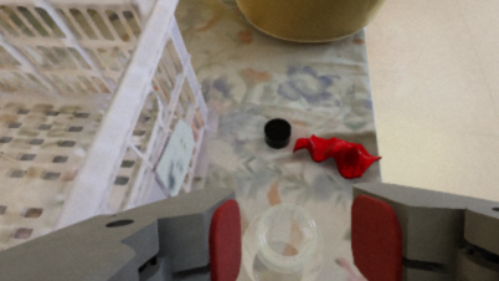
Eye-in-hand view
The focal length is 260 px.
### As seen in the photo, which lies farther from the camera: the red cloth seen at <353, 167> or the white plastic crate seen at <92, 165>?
It would be the red cloth.

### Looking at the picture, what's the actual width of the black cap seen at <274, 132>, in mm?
34 mm or so.

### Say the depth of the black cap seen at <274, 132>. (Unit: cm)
32.7 cm.

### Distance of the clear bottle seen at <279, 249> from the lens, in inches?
It's 11.1 in away.

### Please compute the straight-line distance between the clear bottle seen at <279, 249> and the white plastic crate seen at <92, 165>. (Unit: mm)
Straight line: 200 mm.

